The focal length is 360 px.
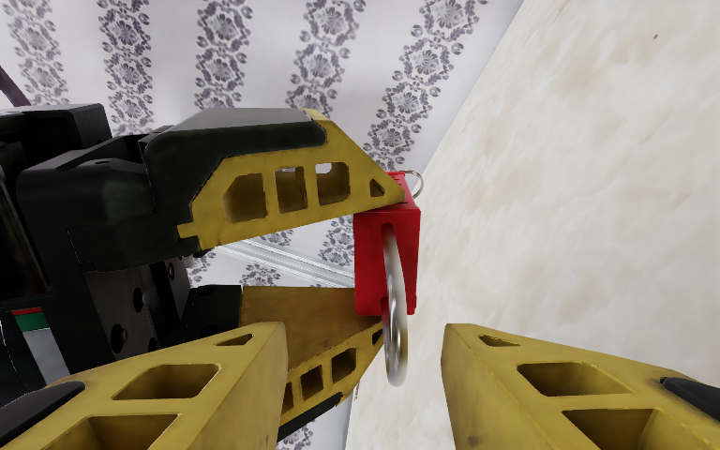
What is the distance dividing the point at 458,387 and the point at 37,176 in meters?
0.084

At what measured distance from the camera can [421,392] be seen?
0.327 meters

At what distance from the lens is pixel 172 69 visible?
0.530 m

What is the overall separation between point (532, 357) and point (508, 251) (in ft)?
0.744

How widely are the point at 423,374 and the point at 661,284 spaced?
227 millimetres

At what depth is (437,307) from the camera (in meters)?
0.356

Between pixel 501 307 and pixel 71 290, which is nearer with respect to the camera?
pixel 71 290

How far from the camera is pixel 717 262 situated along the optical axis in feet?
0.437

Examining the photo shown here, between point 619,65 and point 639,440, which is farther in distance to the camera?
point 619,65

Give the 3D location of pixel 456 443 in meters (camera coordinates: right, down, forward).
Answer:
(0.019, 0.042, 0.070)

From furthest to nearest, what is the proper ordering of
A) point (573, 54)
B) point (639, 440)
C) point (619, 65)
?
point (573, 54) > point (619, 65) > point (639, 440)

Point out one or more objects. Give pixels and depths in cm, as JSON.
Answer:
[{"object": "red padlock", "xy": [381, 272], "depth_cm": 11.6}]

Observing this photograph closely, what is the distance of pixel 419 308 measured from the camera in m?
0.399

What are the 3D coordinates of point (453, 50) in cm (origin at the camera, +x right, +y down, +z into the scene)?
(11.9, -22.2, 46.0)

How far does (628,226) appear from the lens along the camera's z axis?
0.175 m

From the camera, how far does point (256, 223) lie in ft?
0.277

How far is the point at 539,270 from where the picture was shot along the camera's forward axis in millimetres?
227

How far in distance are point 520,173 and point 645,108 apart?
10.3 cm
